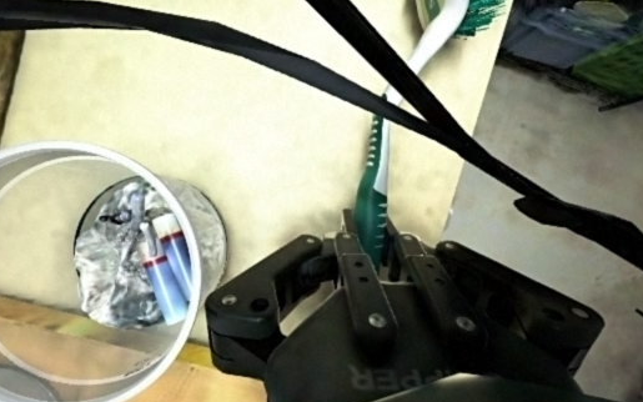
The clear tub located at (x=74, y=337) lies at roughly 13.7 cm from the camera.
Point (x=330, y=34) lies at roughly 17.1 cm from the camera.
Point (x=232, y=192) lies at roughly 17.1 cm from the camera.
